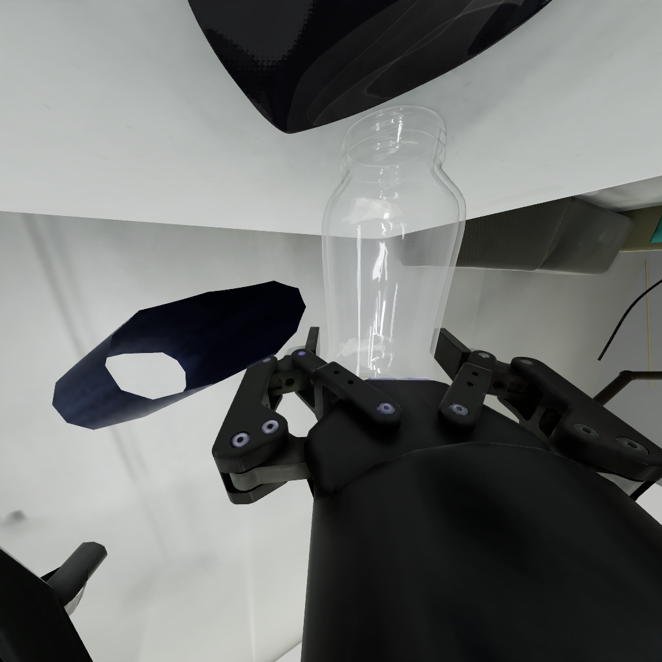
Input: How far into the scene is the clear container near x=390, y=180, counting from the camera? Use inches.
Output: 3.8 in
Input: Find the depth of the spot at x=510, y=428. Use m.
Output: 0.073 m
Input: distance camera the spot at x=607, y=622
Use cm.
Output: 2.1 cm
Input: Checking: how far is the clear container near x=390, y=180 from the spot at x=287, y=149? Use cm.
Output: 8.0 cm
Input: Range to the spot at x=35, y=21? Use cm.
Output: 6.5 cm
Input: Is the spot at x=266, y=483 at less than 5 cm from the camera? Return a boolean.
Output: False
